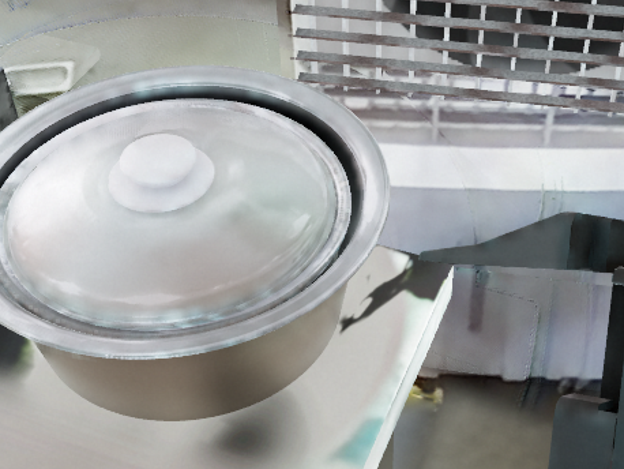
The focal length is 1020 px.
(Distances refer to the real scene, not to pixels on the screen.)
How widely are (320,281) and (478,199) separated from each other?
777 millimetres

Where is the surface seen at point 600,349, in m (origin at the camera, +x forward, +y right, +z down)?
(1.582, 0.451, 0.180)

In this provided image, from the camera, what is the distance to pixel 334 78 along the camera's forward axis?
1.284 meters

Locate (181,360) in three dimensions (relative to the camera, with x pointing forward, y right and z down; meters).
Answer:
(0.595, -0.076, 0.073)

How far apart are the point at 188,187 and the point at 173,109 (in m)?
0.114

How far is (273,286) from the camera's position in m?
0.610

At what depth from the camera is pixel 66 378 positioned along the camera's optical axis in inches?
26.06

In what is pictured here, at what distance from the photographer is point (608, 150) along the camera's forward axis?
1.245 meters

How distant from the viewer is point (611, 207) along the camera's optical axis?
1.303 metres

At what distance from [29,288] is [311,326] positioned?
0.172 metres

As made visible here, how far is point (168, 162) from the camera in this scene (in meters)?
0.633

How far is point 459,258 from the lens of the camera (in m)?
0.393

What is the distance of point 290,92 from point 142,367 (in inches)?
9.59

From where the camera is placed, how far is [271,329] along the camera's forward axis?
22.55 inches

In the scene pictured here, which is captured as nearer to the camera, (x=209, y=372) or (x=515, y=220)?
(x=209, y=372)

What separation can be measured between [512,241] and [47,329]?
31.0 cm

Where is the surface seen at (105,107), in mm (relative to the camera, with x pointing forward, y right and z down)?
(753, -150, -93)

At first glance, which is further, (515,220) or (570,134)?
(515,220)

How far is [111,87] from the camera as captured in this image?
2.472 ft

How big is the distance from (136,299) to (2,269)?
3.79 inches

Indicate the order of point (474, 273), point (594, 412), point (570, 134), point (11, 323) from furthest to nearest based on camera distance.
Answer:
point (474, 273) → point (570, 134) → point (11, 323) → point (594, 412)

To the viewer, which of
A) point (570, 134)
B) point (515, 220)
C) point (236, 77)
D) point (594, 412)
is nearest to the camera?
point (594, 412)

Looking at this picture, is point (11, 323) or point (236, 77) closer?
point (11, 323)
